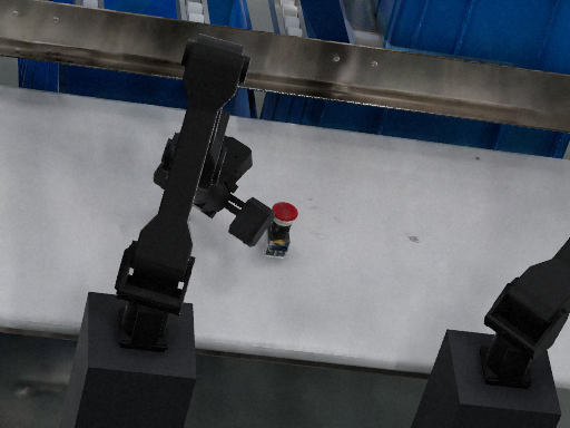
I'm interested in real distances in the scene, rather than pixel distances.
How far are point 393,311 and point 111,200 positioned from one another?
1.477 feet

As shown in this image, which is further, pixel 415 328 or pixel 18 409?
pixel 18 409

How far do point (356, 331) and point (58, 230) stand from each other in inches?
17.98

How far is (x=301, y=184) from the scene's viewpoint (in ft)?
10.82

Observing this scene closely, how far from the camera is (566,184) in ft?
11.31

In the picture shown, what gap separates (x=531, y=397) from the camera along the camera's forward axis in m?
2.83

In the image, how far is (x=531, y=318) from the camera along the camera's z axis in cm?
277.6

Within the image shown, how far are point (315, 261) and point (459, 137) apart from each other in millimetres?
728

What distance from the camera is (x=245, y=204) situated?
9.983ft

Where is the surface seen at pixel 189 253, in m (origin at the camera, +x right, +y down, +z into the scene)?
(-0.120, 0.050, 2.691)

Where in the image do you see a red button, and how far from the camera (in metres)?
(273, 236), 3.127 metres

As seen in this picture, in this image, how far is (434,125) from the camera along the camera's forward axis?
3.79 m

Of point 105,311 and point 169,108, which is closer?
point 105,311

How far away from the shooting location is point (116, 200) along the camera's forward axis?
3.17 m

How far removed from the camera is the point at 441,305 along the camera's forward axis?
3.15 m

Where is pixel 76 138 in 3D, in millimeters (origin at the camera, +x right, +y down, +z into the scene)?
(-319, -115, 3263)

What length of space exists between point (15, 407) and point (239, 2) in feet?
3.17

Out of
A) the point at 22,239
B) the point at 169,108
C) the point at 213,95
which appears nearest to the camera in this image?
the point at 213,95
